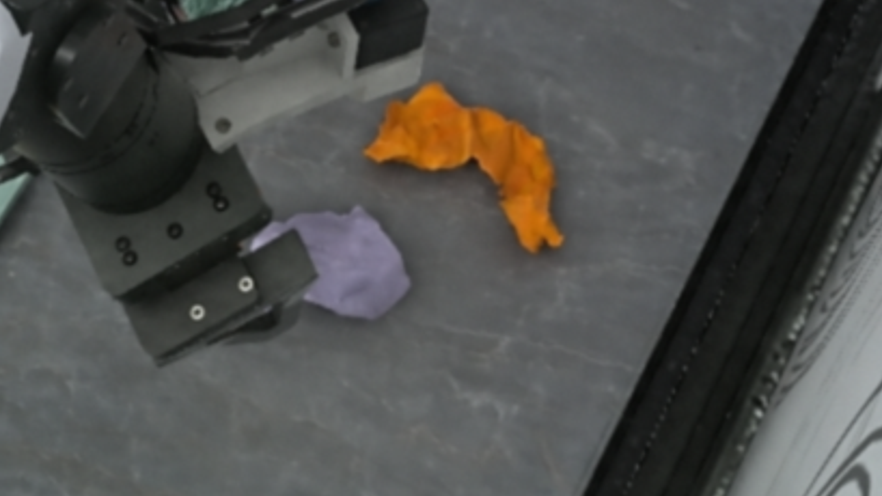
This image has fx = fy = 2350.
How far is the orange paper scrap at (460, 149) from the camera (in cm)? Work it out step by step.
Physical size ≈ 8.3 cm
Opposite edges: (388, 108), (548, 200)
Size in pixels = √((548 - 388)² + (200 - 108)²) = 185 px
Distance = focal length × physical size / size in pixels = 2350 × 8.3 / 185 = 105.4 cm
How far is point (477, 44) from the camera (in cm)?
108.9
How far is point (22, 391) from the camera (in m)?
0.977
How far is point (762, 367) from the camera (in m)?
1.067
